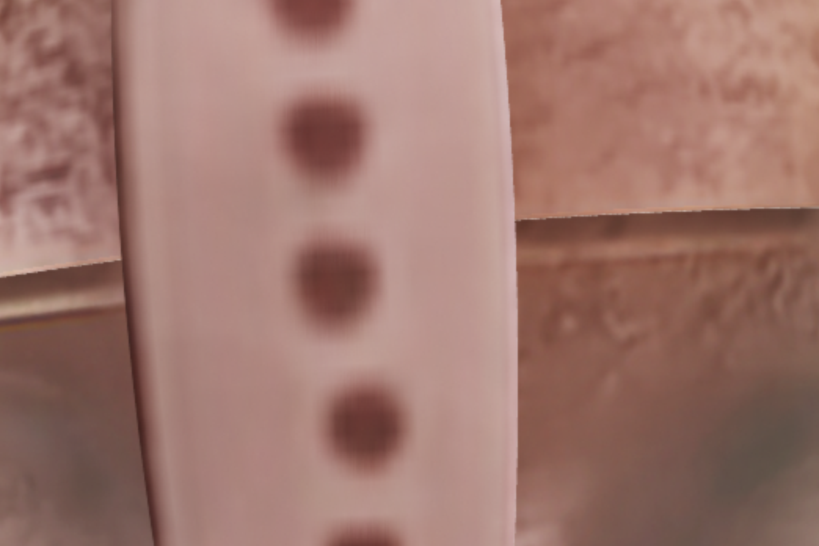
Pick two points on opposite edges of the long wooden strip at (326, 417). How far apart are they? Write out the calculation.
Actual size ≈ 3.0 cm
Endpoints: (138, 427), (517, 407)
Size in the image = √((517 - 138)² + (427 - 407)²) = 380 px
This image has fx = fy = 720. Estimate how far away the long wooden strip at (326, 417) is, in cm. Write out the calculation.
Distance = focal length × actual size / size in the image = 720 × 3.0 / 380 = 5.7 cm
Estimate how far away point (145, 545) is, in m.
0.215
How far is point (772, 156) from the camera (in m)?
0.155
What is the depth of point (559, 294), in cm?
19.4
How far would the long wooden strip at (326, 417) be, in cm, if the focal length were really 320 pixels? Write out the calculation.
Distance = focal length × actual size / size in the image = 320 × 3.0 / 380 = 2.5 cm
